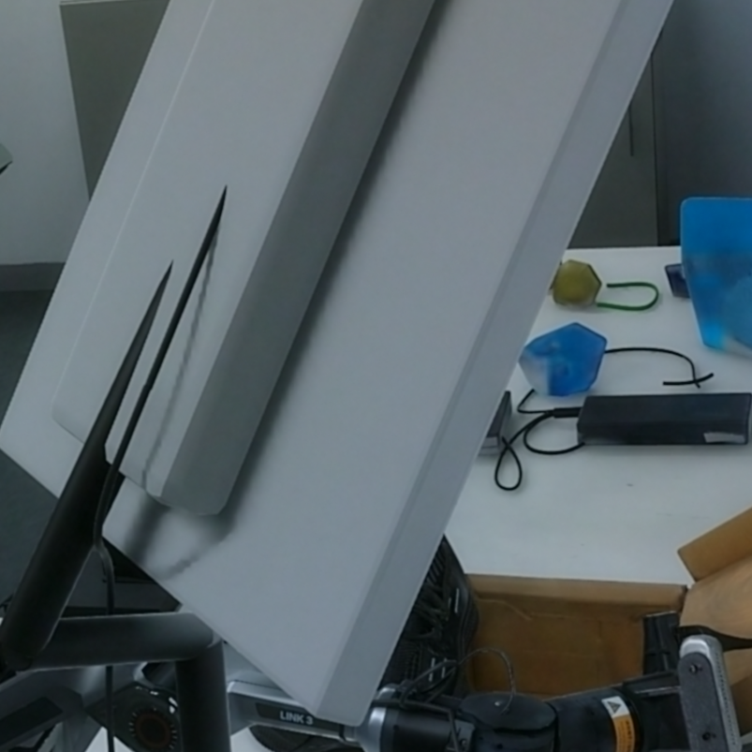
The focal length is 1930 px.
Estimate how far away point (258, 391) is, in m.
0.765
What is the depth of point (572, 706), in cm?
133.3
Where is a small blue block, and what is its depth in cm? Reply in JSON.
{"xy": [560, 372], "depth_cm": 246.6}
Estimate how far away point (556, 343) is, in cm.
246.8
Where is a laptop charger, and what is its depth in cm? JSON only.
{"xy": [688, 417], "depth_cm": 229.3}
